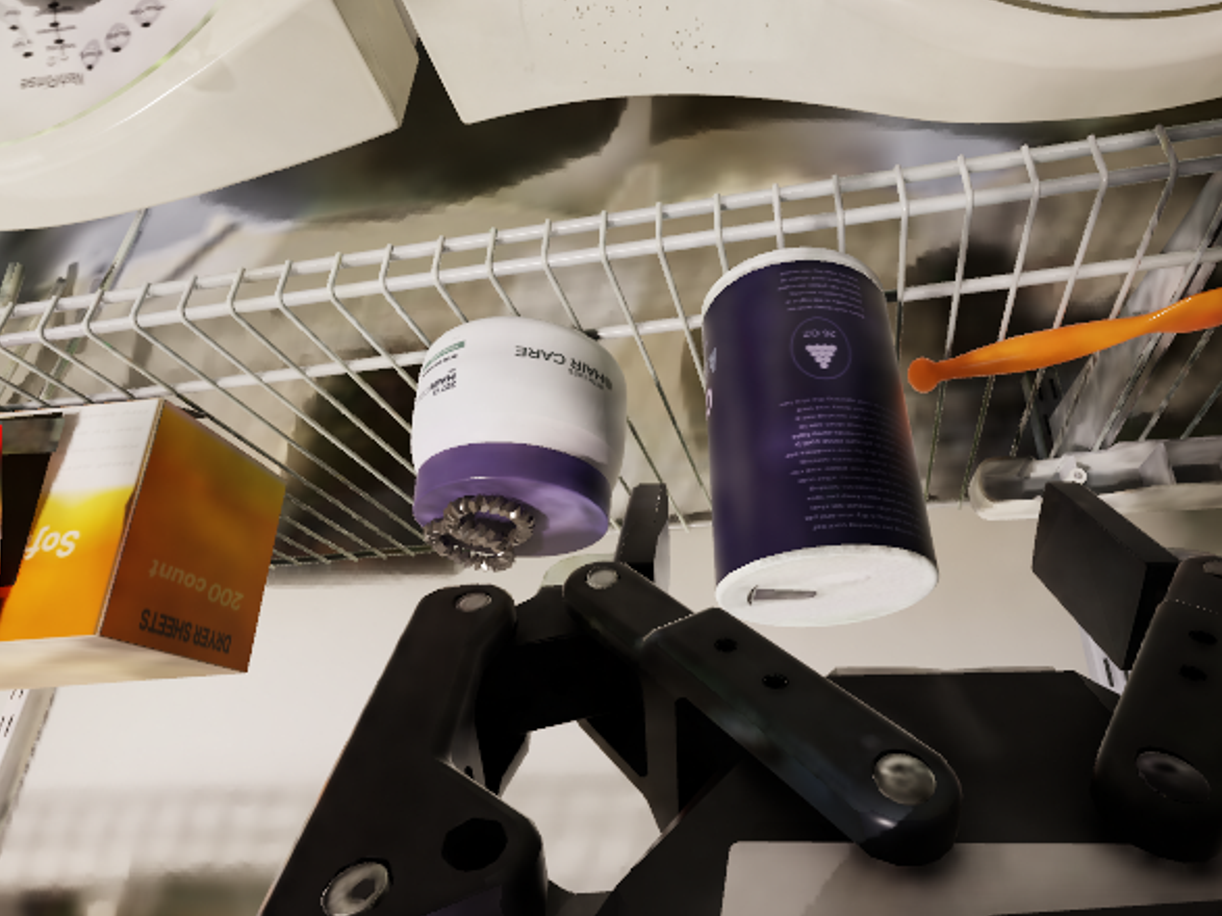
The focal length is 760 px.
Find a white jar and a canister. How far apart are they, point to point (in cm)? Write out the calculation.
White jar: pixel (569, 386), depth ≈ 34.2 cm
Canister: pixel (829, 456), depth ≈ 27.2 cm
Difference across the image ≈ 11.2 cm
Depth difference = 34.2 - 27.2 = 7.0 cm
Straight-line distance = √(difference across the image² + depth difference²) = √(11.2² + 7.0²) = 13.2 cm
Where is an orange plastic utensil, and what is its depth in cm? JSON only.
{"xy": [1068, 342], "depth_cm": 36.5}
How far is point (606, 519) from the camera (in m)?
0.356
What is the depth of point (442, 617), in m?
0.105
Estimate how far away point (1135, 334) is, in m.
0.361
